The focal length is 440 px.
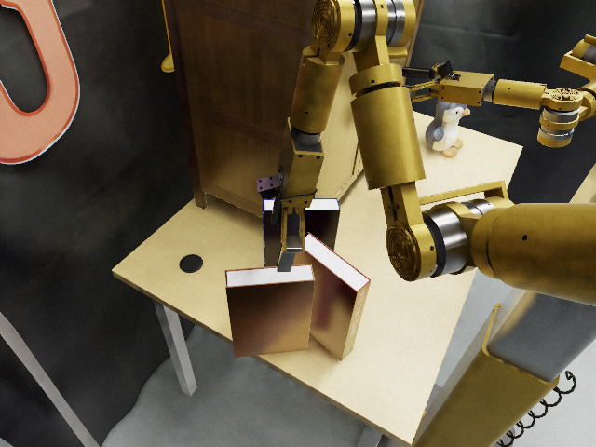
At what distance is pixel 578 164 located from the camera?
6.017ft

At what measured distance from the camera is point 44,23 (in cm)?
79.0

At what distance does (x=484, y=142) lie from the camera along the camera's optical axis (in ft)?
5.12

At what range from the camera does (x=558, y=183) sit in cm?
191.8

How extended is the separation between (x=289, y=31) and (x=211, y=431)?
1342 mm

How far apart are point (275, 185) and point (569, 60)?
0.86m

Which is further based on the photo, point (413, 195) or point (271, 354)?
point (271, 354)

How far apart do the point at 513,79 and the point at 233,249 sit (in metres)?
1.34

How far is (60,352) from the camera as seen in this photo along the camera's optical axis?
1.13 m

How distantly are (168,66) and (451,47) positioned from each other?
118.1 cm

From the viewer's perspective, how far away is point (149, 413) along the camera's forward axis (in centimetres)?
157.2

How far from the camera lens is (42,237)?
940 mm

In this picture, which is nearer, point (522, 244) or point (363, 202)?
point (522, 244)

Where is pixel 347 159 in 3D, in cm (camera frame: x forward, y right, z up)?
(113.3, 12.8, 16.4)

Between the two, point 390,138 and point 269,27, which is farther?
point 269,27

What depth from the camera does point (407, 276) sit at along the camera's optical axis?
0.50 meters

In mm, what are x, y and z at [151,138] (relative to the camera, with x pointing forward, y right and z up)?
(1175, -391, 227)
